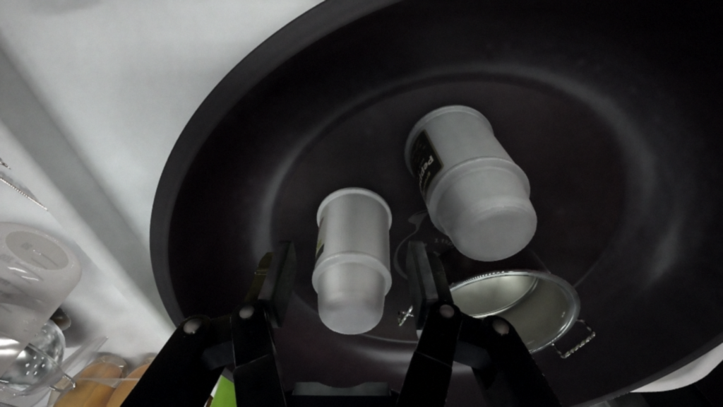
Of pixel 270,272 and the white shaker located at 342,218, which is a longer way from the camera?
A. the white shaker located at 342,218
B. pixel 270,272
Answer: A
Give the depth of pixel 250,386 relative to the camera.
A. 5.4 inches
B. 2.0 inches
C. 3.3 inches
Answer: C
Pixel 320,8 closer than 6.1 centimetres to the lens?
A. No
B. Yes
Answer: A
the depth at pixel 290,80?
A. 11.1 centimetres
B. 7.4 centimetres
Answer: A
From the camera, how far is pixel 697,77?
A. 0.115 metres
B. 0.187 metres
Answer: A
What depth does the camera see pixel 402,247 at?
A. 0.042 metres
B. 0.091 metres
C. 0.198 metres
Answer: C
